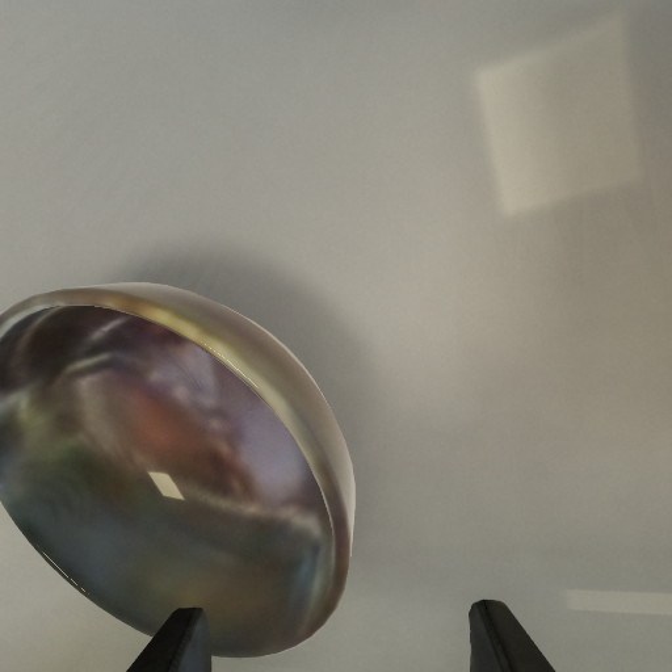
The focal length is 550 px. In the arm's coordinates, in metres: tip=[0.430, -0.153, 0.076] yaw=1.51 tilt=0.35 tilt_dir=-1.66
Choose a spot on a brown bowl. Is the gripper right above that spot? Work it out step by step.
Brown bowl: at (130, 465)
Spot straight below the gripper: (406, 457)
Gap right in the picture ~ -0.078 m
Gap up in the picture ~ -0.016 m
Picture right, in the arm's axes = (cos(yaw), sin(yaw)) = (cos(1.51), sin(1.51)) = (0.061, 0.998)
Picture up, in the arm's axes = (-sin(yaw), cos(yaw)) = (-0.998, 0.061)
Move = gap right * picture right + gap up * picture up = -0.078 * (0.061, 0.998) + (-0.016) * (-0.998, 0.061) = (0.011, -0.079) m
New position = tip + move = (0.430, -0.153) + (0.011, -0.079) = (0.441, -0.232) m
Length of the move = sqrt(0.011**2 + (-0.079)**2) = 0.080 m
Lined up (within 0.02 m)? 0.080 >= 0.02, so no
